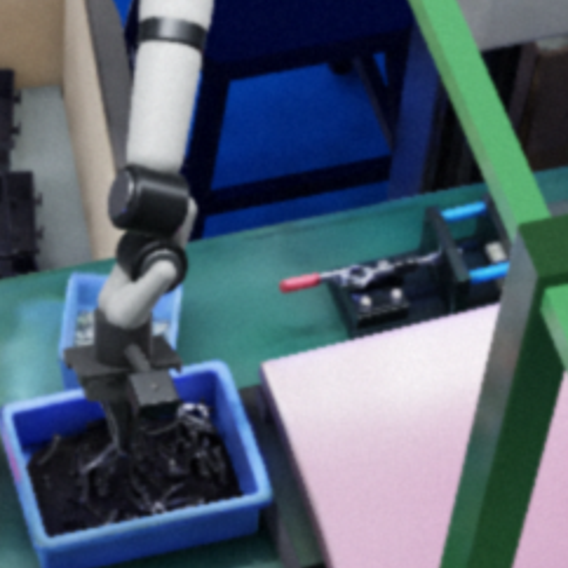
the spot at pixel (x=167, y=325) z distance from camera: 3.21 m
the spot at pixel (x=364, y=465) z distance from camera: 3.01 m
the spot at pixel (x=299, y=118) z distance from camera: 4.39 m
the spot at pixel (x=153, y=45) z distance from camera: 2.89 m
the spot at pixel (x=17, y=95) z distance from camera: 3.93 m
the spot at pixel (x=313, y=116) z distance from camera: 4.40 m
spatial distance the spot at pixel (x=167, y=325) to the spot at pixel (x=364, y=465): 0.32 m
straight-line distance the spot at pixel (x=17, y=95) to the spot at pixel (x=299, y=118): 0.59 m
